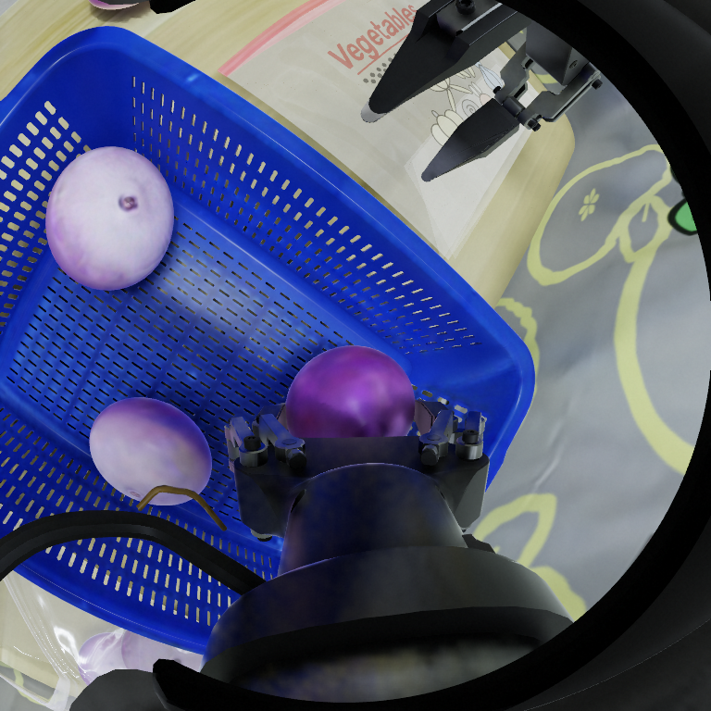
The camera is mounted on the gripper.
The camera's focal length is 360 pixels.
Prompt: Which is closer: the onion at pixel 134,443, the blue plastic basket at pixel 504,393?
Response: onion

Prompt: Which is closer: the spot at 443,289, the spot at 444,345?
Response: spot at 443,289

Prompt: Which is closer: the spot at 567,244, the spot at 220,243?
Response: spot at 220,243

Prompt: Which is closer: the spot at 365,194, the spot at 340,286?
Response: spot at 365,194

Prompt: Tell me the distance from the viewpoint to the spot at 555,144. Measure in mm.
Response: 342

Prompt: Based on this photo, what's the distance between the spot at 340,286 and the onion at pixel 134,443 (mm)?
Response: 153

